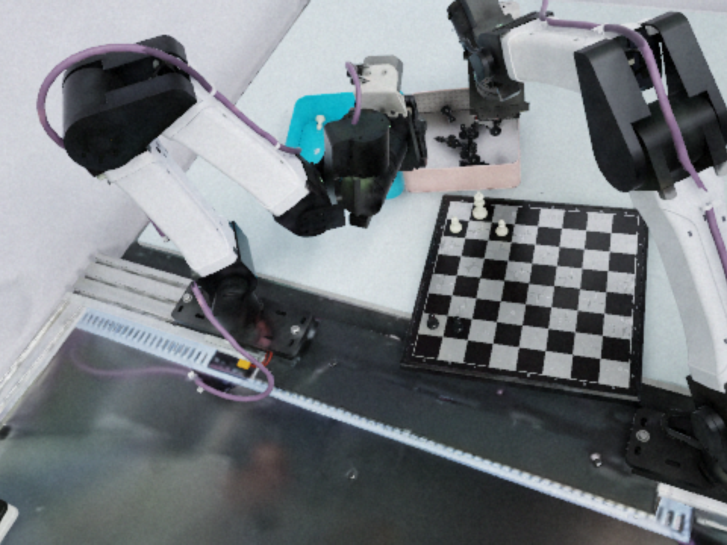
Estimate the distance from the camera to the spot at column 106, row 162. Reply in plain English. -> Looks like 635 mm.
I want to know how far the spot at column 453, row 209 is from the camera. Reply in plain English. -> About 994 mm from the camera.
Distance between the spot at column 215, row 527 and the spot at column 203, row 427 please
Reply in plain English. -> Roughly 131 mm in a straight line.
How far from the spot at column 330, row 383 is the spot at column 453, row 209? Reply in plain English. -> About 310 mm apart.
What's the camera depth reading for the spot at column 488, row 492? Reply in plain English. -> Close to 771 mm.
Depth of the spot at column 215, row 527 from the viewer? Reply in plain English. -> Its depth is about 805 mm.
